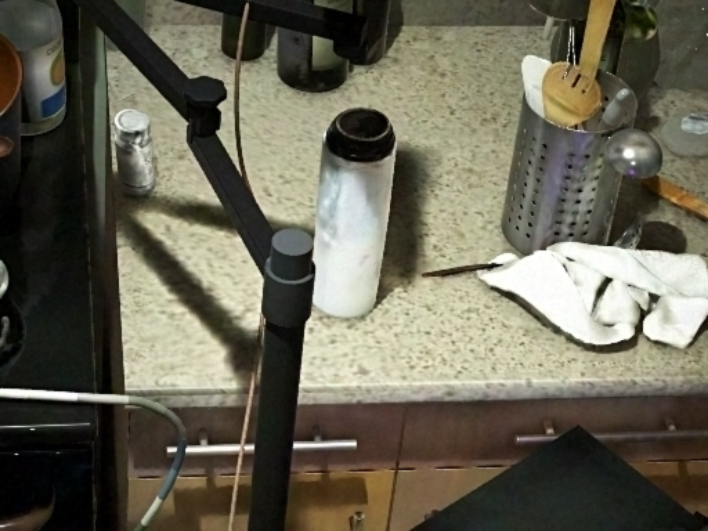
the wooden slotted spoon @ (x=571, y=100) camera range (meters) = 2.04
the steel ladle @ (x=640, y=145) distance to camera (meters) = 2.05
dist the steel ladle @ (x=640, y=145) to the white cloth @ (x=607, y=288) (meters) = 0.15
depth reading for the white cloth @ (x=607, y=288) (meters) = 2.10
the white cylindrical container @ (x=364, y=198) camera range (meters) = 2.00
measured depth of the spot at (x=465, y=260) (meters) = 2.19
